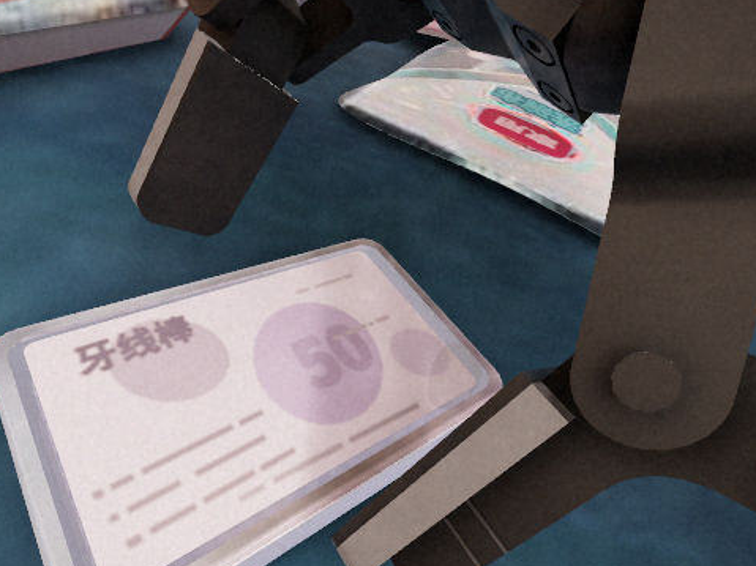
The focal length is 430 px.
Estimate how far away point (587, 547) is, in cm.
10.6
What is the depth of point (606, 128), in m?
0.25
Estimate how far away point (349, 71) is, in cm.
25.0
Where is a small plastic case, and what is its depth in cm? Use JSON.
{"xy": [149, 513], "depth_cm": 6.6}
